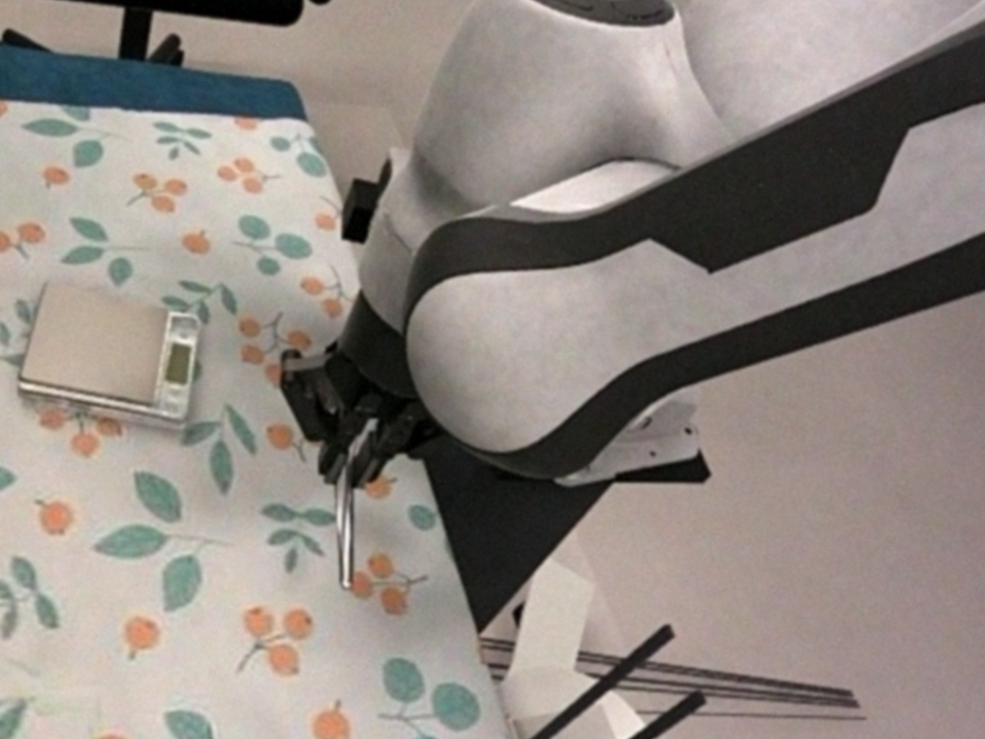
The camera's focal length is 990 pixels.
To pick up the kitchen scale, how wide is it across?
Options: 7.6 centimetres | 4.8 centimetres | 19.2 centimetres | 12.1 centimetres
12.1 centimetres
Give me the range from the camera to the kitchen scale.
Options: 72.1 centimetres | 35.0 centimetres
72.1 centimetres
